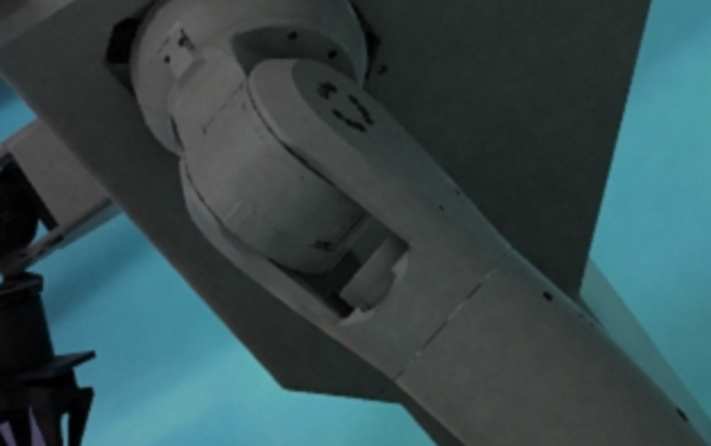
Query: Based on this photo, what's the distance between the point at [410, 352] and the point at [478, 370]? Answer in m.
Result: Roughly 0.05 m in a straight line.
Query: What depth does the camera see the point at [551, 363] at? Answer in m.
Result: It's about 2.21 m away.
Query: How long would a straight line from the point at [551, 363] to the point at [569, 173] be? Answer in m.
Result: They're about 0.33 m apart.
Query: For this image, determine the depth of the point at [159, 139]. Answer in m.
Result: 2.35 m, roughly.
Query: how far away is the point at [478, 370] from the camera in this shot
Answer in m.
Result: About 2.21 m.
